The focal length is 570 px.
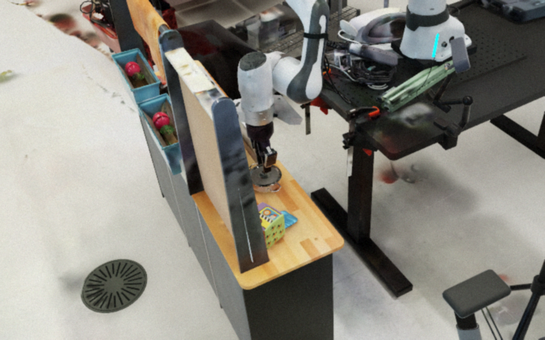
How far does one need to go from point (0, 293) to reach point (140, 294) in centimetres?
55.7

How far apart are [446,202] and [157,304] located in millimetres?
1230

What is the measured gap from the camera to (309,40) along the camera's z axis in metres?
1.371

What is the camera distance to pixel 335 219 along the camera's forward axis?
7.466ft

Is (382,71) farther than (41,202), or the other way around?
(41,202)

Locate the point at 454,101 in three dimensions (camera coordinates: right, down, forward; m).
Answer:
(0.467, -0.176, 1.451)

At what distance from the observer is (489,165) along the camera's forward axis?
2.501m

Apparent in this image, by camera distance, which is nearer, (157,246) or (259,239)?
(259,239)

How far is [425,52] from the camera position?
1.723 m

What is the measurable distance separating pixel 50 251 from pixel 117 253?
0.285m

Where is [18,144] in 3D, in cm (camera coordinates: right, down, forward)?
(-130.3, -12.9, 289.5)

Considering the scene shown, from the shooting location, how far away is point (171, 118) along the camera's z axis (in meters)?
1.762

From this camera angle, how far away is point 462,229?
2.233 metres

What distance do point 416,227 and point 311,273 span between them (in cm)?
84.0

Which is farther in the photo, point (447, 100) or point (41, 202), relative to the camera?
point (41, 202)

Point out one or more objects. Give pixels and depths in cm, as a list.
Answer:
- red toy (157, 118): 169.7 cm

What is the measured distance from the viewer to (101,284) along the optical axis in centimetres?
216.9

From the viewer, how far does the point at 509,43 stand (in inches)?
74.81
